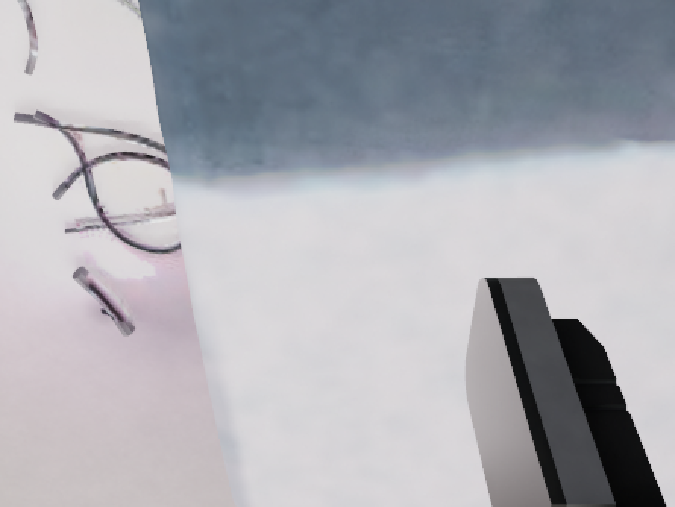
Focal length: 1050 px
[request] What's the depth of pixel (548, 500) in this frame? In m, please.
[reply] approx. 0.114 m
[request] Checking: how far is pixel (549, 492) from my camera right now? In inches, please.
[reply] approx. 4.5 in
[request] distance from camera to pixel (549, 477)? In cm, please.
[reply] approx. 11.5 cm
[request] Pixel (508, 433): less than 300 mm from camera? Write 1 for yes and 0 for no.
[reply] 1
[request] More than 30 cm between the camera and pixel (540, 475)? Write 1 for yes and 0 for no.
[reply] 0
